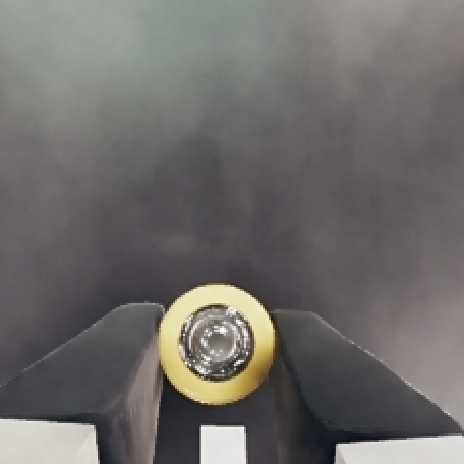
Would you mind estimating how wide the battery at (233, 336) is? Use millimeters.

14 mm wide.

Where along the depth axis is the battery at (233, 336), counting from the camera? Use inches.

2.3 in from the camera.

